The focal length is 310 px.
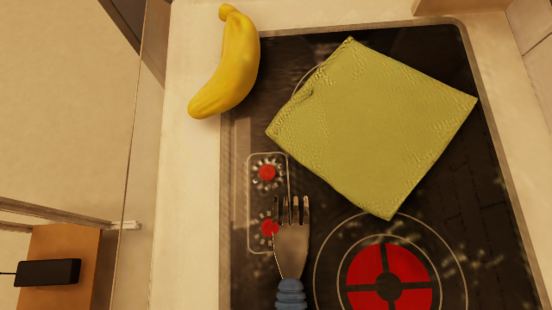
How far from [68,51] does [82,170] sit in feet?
1.538

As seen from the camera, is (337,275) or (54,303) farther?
(54,303)

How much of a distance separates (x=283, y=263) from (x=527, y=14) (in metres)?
0.254

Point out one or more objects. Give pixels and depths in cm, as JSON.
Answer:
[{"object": "green cloth", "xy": [371, 162], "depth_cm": 20.7}, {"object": "yellow banana", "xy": [246, 51], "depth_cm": 21.8}, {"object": "utensil", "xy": [289, 238], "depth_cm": 19.8}]

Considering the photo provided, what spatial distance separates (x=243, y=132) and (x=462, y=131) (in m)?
0.155

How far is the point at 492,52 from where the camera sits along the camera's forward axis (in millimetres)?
242

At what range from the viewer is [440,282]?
0.187m

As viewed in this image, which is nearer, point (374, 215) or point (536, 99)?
point (374, 215)

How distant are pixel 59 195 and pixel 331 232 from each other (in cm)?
101.2

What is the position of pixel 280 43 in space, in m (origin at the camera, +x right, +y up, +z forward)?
(0.004, 0.090, 0.250)

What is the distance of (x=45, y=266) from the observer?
750 millimetres

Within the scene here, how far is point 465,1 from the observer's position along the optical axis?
0.799ft

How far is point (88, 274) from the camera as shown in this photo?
0.774m

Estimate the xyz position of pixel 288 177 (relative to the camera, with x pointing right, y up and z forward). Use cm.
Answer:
(0.9, -1.6, 21.3)

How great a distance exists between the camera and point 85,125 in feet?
3.320

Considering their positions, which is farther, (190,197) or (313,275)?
(190,197)

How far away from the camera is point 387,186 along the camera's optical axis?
201 millimetres

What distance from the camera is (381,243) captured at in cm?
19.6
